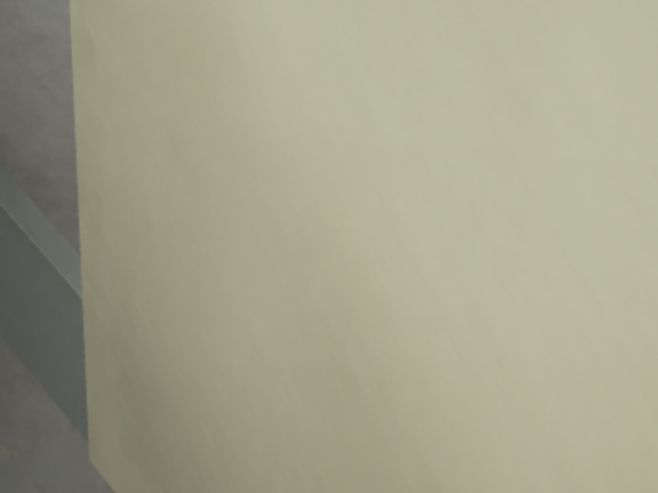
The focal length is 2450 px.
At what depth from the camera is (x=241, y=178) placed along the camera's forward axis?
2.764 ft

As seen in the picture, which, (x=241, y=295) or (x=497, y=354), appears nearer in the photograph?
(x=497, y=354)

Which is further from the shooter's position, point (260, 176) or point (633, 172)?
point (260, 176)

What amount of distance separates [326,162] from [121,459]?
305 mm

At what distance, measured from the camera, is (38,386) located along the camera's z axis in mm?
1261

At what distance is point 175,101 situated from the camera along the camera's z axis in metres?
0.864

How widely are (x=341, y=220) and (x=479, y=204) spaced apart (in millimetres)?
88

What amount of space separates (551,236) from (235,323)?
23.1 cm

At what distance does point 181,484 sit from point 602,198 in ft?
1.271

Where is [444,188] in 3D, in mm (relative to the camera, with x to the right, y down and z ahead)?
(34, -17, 726)

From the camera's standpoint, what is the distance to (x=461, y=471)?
787 mm

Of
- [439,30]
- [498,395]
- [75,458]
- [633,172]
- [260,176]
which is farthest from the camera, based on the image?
[75,458]

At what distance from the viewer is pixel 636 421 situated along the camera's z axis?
685 millimetres

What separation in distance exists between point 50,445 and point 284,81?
48.7cm

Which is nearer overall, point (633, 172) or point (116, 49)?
point (633, 172)

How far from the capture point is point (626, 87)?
2.056 ft

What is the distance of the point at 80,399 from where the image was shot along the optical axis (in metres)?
1.220

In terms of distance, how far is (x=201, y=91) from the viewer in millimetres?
843

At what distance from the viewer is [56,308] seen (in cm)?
119.8

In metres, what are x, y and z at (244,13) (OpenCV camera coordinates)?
(-0.027, -0.075, 0.793)

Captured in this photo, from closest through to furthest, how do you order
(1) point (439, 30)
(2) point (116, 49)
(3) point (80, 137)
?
(1) point (439, 30) < (2) point (116, 49) < (3) point (80, 137)

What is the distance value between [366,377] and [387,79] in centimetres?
12.9

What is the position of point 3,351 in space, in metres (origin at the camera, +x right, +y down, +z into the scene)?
(-0.169, 0.055, 1.278)
